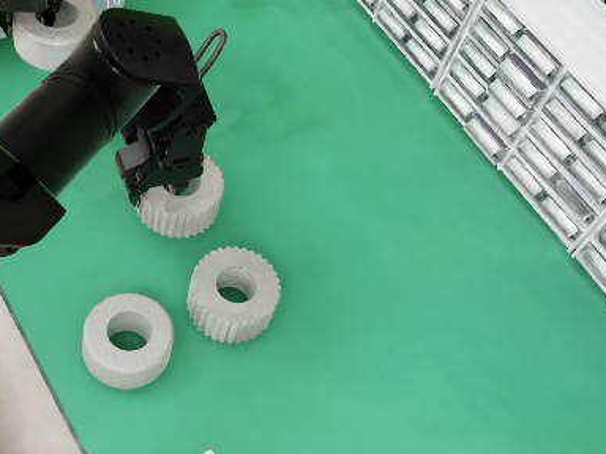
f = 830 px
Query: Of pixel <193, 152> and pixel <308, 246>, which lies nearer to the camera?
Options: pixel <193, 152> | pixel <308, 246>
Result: pixel <193, 152>
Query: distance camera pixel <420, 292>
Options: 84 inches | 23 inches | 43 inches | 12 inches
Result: 43 inches
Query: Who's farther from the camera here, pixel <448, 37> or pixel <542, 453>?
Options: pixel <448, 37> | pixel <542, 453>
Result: pixel <448, 37>
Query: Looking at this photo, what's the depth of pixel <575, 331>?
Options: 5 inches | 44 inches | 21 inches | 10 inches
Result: 44 inches
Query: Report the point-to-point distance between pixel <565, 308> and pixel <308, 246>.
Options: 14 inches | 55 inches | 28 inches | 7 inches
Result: 14 inches
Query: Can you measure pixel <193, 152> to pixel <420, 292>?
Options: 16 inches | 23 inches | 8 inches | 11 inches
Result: 16 inches
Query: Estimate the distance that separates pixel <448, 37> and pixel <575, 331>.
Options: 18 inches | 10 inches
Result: 18 inches
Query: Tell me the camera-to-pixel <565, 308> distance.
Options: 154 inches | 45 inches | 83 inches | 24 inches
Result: 45 inches
